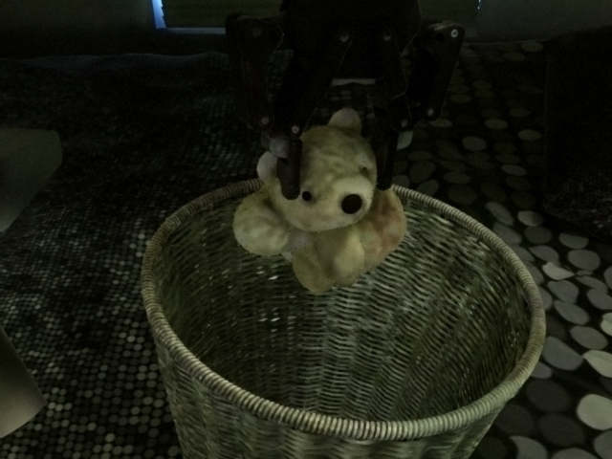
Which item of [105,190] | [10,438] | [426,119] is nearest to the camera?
[426,119]

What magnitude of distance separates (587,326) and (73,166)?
84.0 centimetres

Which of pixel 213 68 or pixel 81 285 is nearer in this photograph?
pixel 81 285

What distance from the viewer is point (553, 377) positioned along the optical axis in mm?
742

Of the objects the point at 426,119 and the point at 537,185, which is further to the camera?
the point at 537,185

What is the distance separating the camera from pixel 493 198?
1.00 metres

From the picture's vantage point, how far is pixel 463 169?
1.06m

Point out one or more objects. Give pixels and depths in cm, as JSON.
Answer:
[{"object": "wicker basket", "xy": [214, 406], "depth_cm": 40.2}, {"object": "cream plush bear", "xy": [332, 193], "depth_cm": 39.6}]

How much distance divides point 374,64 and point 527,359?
0.661 feet

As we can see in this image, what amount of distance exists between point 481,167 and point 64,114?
785mm

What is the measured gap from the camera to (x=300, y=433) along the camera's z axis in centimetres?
37.5

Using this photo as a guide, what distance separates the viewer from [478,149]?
3.789 feet

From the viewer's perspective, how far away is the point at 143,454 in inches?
27.03

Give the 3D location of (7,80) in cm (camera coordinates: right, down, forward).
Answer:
(-63.2, -31.4, 144.6)

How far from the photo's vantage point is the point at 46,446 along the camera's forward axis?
709 millimetres

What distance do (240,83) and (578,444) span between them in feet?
1.70

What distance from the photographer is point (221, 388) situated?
38.1 cm

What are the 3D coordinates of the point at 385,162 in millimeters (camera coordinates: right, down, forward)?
(49, -41, 419)
